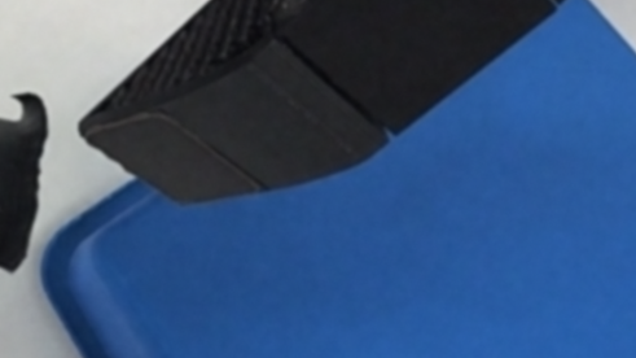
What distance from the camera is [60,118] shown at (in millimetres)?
417

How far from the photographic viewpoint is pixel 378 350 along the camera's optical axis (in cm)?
34.4

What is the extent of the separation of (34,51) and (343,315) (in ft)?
0.712

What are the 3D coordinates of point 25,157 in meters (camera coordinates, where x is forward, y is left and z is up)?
(0.208, 0.076, 0.005)

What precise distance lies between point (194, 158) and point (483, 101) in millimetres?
276

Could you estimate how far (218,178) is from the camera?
0.444 feet

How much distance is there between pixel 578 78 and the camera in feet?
1.326

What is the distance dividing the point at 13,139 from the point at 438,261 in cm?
20.2

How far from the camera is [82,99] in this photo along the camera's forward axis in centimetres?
42.3

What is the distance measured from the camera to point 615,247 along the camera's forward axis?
0.384 metres

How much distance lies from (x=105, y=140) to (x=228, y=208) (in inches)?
8.30

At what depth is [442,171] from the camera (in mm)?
373

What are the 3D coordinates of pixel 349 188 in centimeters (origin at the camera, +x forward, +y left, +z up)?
(36.0, -1.3, -0.4)

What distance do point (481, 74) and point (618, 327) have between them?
123 mm

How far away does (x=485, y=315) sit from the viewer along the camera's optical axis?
1.180ft

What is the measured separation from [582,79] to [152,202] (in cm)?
21.1

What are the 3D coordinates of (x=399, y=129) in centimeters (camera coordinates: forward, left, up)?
(12.1, -1.2, 0.7)

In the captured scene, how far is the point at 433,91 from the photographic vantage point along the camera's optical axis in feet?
0.389
